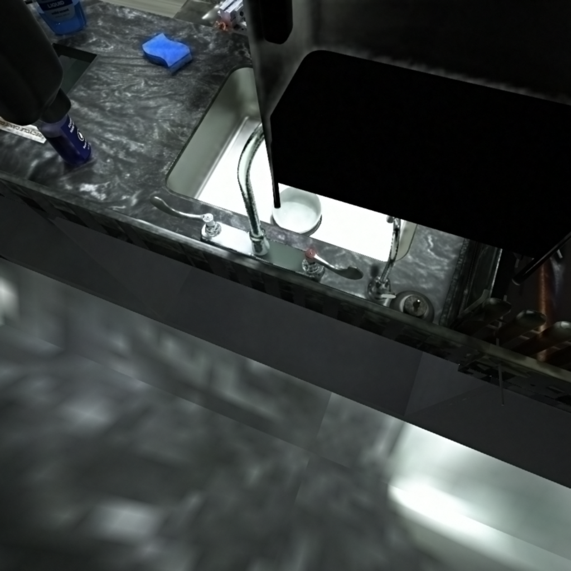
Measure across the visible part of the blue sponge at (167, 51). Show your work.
Actual size ≈ 6.4 cm
Edges: (160, 63), (173, 41)
Size in the image = √((173 − 160)² + (63 − 41)²) = 26 px
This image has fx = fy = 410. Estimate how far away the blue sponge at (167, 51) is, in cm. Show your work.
Depth = focal length × actual size / size in the image = 410 × 6.4 / 26 = 100.9 cm
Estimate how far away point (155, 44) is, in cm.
100.6
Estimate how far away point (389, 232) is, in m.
0.959
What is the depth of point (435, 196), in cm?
39.5
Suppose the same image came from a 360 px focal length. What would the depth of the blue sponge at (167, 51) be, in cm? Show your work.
Depth = focal length × actual size / size in the image = 360 × 6.4 / 26 = 88.6 cm
